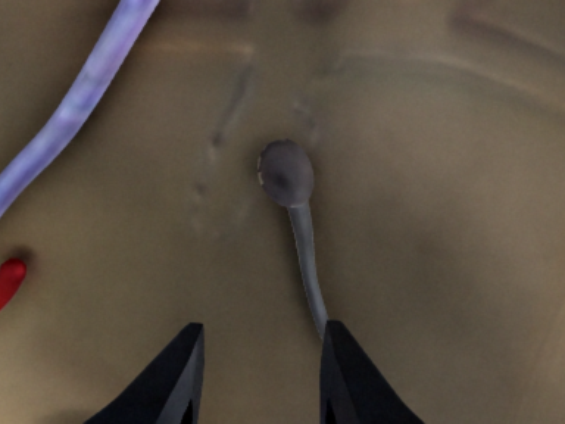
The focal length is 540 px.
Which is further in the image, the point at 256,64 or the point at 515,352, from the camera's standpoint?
the point at 515,352

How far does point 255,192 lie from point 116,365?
7.1 cm

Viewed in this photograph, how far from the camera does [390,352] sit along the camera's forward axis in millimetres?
153

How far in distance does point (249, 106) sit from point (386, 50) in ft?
0.106

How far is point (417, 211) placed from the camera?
133 millimetres

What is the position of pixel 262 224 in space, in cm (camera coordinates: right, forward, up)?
(-0.5, 13.7, -0.3)

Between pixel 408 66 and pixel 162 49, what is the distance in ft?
0.176

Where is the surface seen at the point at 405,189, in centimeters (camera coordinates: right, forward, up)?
(2.9, 13.1, 0.5)

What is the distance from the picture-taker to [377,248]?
0.454ft

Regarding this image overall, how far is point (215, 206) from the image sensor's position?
0.135 metres

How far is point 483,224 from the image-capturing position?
0.441 feet

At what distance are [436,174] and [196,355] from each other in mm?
69

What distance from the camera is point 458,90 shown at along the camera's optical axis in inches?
4.72

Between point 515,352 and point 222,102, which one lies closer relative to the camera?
point 222,102

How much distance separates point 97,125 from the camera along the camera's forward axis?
0.127m

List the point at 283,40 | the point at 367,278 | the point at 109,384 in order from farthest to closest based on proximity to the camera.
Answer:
1. the point at 109,384
2. the point at 367,278
3. the point at 283,40

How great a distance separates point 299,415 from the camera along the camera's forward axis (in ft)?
0.543
